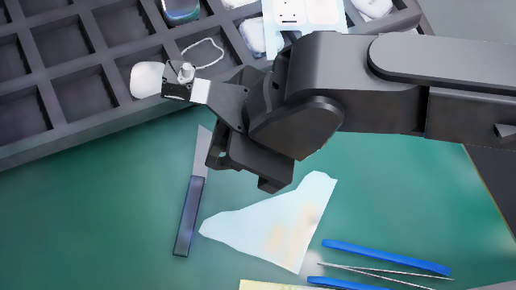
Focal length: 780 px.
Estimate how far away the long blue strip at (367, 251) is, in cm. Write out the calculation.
Real span: about 13.0 cm
Opposite edges: (321, 241), (450, 271)
Span in pixels = sqrt((450 - 321)^2 + (271 - 241)^2) = 132 px
Depth = focal length * real span / span in pixels = 780 * 13.0 / 132 = 76.8 cm
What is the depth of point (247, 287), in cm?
74.8
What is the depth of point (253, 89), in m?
0.65
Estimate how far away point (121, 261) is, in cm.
75.6
